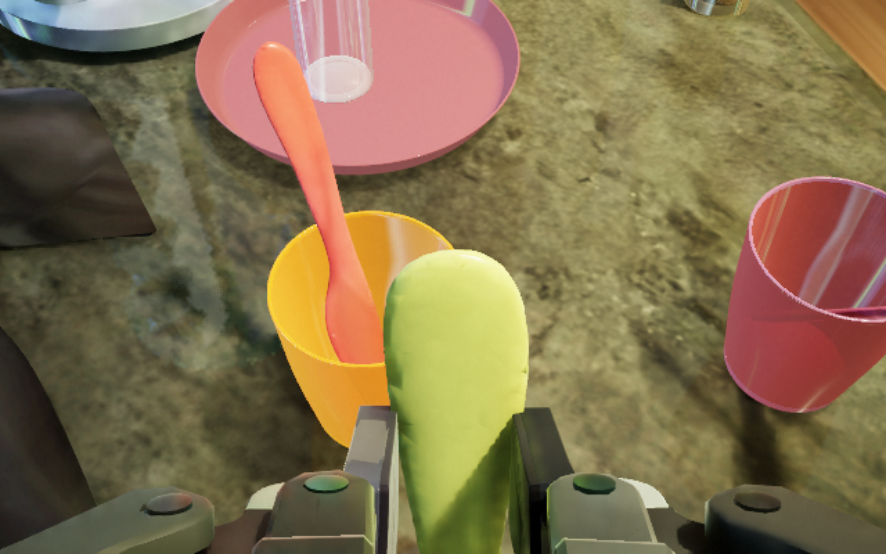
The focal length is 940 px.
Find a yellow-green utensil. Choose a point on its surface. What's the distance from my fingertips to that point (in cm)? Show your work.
Where the fingertips would meet: at (456, 458), depth ≈ 16.3 cm
Yellow-green utensil: at (460, 396), depth ≈ 15.4 cm
Ahead = object depth - fingertip depth = 15.4 - 16.3 = -0.9 cm
Right of the fingertips ≈ 0.0 cm
Down from the fingertips ≈ -1.2 cm
Total distance = √(ahead² + right² + down²) = √((-0.9)² + 0.0² + (-1.2)²) = 1.5 cm
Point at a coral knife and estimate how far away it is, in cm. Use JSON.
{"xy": [296, 141], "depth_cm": 35.7}
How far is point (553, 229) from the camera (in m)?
0.48
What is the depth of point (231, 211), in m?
0.49
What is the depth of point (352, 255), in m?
0.38
